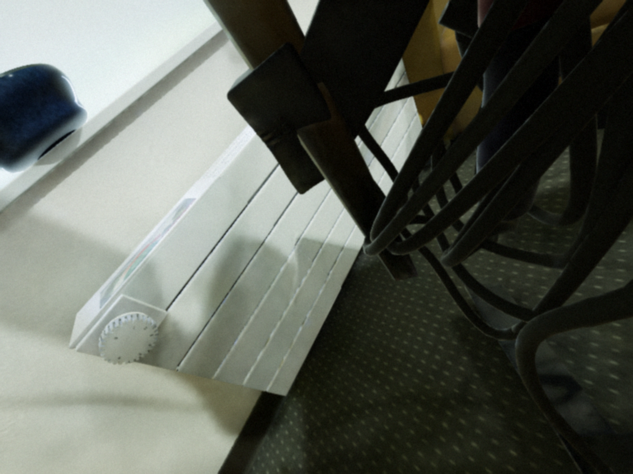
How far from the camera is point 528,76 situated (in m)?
0.051

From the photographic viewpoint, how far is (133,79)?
0.653 metres

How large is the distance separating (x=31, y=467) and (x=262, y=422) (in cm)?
45.8

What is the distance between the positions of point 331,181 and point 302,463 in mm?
784

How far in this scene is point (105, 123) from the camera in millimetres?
360

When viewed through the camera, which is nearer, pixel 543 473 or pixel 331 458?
pixel 543 473

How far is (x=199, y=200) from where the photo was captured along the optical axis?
0.367 meters

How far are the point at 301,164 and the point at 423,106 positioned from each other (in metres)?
0.916

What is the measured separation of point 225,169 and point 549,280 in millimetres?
753

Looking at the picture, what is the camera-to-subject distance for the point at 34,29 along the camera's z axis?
0.527m

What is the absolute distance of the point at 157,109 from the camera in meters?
0.414

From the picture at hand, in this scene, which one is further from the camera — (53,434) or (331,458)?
(331,458)

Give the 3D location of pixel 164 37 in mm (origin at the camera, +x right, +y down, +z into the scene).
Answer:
(-464, -610, 690)

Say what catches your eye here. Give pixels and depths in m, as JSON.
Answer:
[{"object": "thermostat knob", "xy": [134, 339], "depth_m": 0.292}]

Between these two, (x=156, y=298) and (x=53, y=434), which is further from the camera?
(x=53, y=434)

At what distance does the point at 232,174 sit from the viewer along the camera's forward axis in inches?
15.72

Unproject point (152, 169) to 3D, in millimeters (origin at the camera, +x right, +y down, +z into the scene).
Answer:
(-304, -125, 420)

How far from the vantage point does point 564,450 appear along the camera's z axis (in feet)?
1.278
